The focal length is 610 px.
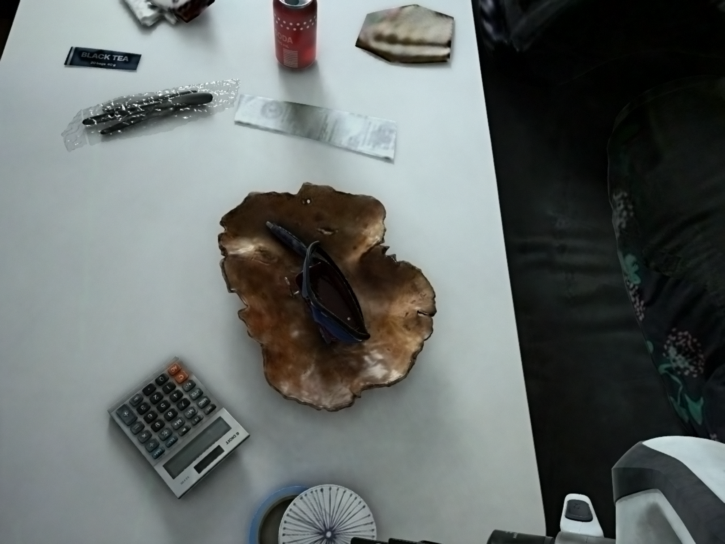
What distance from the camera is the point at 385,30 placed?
40.80 inches

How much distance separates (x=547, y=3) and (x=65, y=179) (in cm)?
89.9

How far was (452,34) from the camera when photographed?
1.058 m

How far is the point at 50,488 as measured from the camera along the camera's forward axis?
67.4cm

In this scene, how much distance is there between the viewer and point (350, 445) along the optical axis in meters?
0.722

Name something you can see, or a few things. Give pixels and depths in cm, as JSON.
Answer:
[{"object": "grey calculator", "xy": [180, 455], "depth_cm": 68.3}, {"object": "red soda can", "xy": [290, 27], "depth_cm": 90.8}, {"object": "white strip", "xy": [362, 133], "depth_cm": 93.8}, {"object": "flat polygonal slab", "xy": [431, 36], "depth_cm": 103.6}, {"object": "black tea packet", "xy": [118, 62], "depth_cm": 96.3}, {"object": "dark sticks", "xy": [163, 111], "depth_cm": 91.3}]

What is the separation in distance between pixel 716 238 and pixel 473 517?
59.2 cm

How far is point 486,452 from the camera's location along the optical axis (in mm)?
732

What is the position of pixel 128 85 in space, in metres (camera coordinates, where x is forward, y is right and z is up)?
(0.946, -0.361, 0.287)

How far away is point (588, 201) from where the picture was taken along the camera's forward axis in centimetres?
118.1

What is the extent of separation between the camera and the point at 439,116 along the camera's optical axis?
0.969 meters

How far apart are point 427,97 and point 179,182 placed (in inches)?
16.22

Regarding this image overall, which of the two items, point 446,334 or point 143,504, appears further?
point 446,334

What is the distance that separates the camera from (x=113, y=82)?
947mm

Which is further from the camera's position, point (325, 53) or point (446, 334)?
point (325, 53)

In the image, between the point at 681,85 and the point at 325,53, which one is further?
the point at 681,85

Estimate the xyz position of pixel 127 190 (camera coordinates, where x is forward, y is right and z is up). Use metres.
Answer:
(0.859, -0.329, 0.115)

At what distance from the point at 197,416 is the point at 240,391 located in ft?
0.193
